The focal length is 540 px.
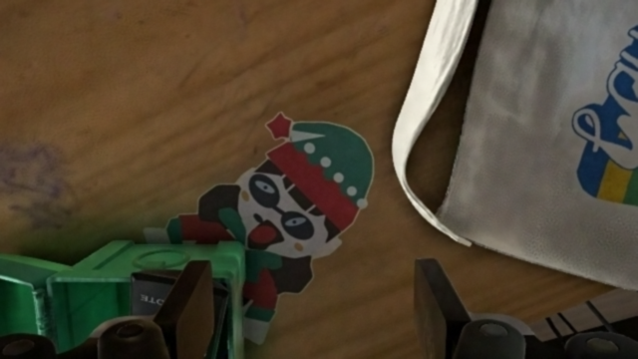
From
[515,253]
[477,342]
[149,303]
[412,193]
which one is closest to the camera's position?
[477,342]

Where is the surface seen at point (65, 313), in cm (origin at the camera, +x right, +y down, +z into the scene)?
(-11.0, 5.8, 23.5)

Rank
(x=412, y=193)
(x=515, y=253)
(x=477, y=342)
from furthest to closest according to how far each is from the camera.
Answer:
(x=515, y=253) > (x=412, y=193) > (x=477, y=342)

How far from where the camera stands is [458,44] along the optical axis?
0.801 feet

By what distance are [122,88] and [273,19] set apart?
0.082m

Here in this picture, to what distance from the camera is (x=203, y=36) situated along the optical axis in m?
0.260

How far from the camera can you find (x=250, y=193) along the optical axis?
278 millimetres

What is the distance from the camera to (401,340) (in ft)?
0.973

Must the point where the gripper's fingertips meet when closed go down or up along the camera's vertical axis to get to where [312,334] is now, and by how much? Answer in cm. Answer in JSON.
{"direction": "down", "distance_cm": 5.4}

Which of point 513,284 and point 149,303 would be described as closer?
point 149,303

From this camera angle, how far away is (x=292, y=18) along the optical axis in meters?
0.259

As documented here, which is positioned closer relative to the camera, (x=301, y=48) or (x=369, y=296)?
(x=301, y=48)

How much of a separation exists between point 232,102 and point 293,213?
0.211ft

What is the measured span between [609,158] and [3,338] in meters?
0.270

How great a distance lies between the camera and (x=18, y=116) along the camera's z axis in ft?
0.879

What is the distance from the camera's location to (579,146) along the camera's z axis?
0.270m

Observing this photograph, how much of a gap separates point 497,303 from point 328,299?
9.1 centimetres

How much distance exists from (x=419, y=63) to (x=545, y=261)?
123mm

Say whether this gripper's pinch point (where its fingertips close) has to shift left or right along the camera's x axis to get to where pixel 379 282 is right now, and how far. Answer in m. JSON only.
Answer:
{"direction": "right", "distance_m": 0.034}

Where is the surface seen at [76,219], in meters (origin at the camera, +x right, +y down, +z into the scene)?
(-0.125, 0.021, 0.280)

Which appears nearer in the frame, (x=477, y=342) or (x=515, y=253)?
(x=477, y=342)

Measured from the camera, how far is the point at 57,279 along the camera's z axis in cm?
22.2

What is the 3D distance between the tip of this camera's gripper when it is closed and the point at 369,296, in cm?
14.3

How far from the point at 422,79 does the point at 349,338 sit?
0.144 meters

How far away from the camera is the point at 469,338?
101mm

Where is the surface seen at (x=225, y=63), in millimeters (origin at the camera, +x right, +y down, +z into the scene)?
(-45, -56, 263)

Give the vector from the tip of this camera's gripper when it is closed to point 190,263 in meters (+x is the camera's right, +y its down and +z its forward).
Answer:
(-0.032, -0.008, -0.012)
